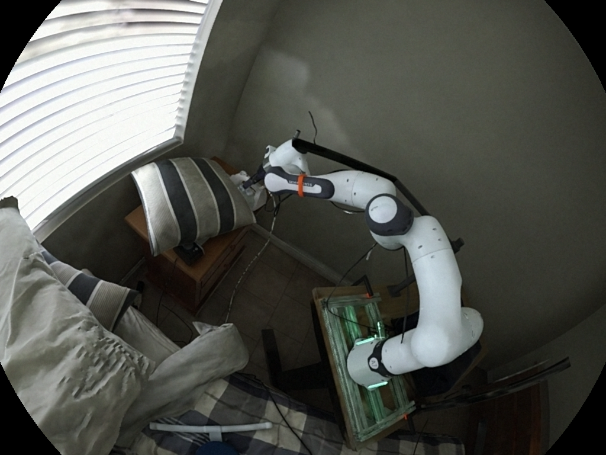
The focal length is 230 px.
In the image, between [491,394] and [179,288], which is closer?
[491,394]

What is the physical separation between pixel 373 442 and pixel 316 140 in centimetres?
140.3

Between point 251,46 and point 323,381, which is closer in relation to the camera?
point 323,381

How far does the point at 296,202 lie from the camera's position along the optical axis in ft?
4.995

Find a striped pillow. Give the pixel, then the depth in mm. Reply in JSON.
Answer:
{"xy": [209, 198], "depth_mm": 752}

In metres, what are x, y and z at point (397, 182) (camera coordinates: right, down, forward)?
(0.372, -0.178, 0.835)

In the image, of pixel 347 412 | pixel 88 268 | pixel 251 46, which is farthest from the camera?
pixel 251 46

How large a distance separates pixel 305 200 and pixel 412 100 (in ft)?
2.942

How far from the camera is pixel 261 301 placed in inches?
57.66

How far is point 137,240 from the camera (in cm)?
101.1

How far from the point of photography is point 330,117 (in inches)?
43.73

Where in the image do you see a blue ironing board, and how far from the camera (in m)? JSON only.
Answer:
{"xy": [216, 444], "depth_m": 0.382}

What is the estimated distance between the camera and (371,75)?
904 mm

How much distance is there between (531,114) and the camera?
24.94 inches

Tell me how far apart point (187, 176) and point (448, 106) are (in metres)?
1.198

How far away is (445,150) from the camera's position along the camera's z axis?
0.972m

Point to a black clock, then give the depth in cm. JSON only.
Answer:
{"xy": [194, 249], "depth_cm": 74.9}

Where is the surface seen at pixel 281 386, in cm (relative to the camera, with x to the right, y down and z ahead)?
(-11.2, 82.7, 98.6)

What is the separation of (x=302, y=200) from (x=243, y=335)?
943 mm

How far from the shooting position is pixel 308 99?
109.1cm
